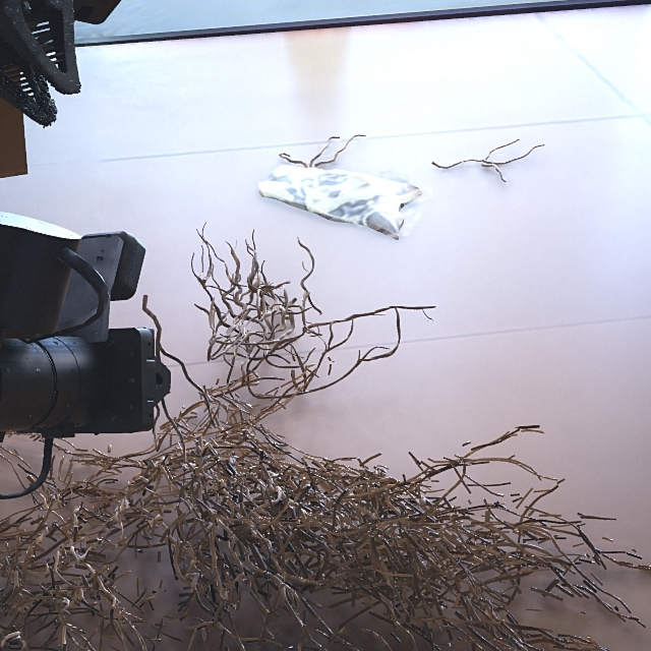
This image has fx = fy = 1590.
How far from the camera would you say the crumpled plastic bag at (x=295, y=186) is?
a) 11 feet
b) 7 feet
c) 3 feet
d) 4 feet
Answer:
b
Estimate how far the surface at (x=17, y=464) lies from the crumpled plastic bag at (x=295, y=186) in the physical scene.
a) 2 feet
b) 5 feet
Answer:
a
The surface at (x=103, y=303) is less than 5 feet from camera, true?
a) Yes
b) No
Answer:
a
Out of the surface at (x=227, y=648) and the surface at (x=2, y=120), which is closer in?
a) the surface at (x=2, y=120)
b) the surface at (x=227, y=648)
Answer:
b
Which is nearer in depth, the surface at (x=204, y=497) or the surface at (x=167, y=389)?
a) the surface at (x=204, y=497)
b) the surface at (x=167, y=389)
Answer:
b
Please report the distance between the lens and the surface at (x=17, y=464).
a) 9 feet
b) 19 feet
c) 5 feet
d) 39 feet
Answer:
c
